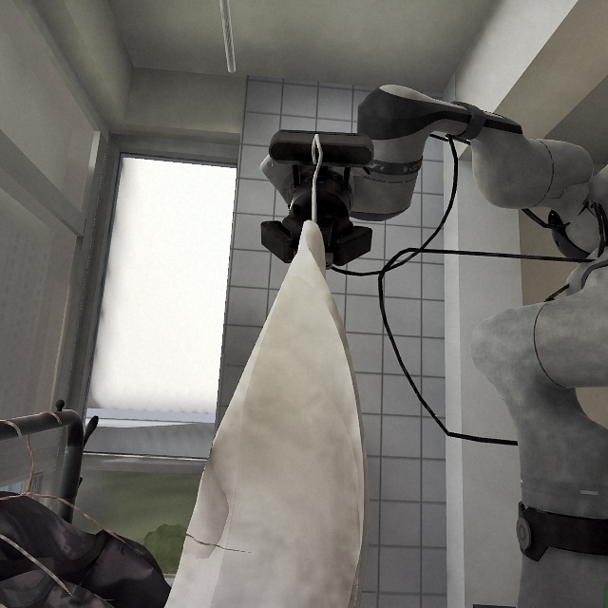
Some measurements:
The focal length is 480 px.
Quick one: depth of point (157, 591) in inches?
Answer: 23.3 in
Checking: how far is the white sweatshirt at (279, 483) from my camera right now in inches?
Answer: 8.0 in
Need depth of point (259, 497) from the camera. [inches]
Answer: 8.2 in
